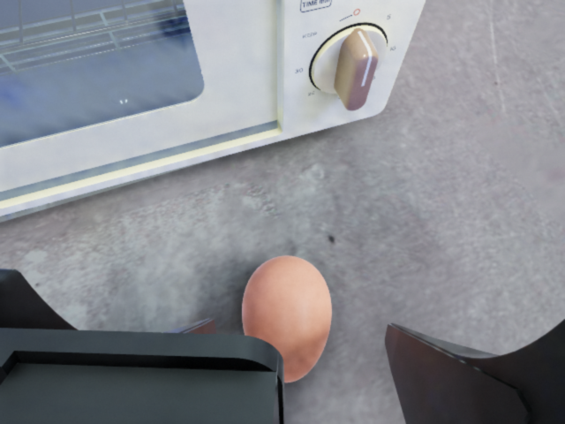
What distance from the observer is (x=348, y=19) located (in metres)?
0.149

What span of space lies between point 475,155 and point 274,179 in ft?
0.434

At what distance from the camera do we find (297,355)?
15.4 cm

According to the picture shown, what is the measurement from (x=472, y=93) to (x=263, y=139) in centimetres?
16.3

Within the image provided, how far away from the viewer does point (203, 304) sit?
198mm

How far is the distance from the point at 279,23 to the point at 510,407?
0.143 metres

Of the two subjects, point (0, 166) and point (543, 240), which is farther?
point (543, 240)

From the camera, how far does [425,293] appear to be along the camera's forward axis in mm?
201

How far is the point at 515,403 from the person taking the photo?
0.222 ft

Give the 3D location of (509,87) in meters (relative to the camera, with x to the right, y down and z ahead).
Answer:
(0.163, -0.090, 0.264)

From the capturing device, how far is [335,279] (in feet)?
0.669

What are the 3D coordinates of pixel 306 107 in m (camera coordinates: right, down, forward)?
(0.013, -0.054, 0.190)

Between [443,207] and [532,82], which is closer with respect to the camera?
[443,207]

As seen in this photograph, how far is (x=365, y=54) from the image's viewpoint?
14.8 centimetres

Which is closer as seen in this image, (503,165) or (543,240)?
(543,240)

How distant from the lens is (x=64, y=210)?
8.68 inches

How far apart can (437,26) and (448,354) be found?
27.8 cm
